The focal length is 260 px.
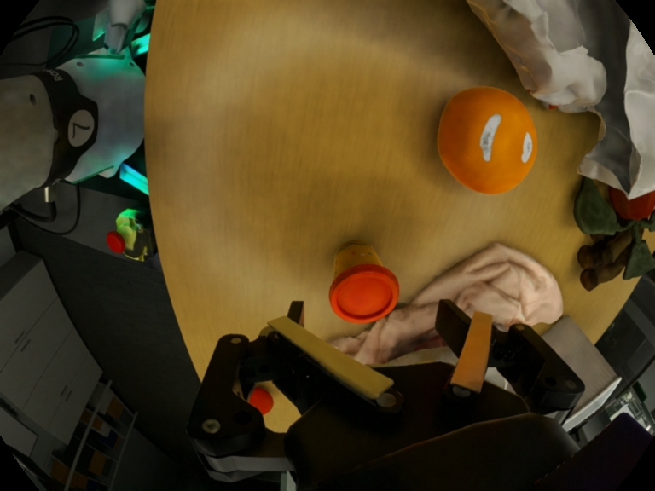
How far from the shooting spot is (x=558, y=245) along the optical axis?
22.9 cm

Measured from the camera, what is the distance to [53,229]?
1.127 feet

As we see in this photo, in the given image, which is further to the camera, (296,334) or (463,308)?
(463,308)

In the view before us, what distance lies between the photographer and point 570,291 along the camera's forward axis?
10.75 inches

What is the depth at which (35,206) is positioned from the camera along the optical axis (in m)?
0.312

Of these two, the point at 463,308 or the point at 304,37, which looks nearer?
the point at 304,37

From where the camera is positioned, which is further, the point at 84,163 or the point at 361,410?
the point at 84,163

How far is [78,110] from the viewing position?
0.131 metres

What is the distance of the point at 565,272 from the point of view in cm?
25.2

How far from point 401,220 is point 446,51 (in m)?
0.145

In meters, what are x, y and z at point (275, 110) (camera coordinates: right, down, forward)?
(-0.037, -0.097, 0.167)

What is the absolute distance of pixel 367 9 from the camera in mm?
129

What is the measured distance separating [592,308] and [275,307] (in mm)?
566

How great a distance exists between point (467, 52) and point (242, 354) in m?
0.243

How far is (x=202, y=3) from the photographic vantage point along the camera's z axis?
0.387 feet

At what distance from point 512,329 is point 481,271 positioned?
0.132 metres

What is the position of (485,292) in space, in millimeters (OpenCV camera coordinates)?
(150, 45, 213)
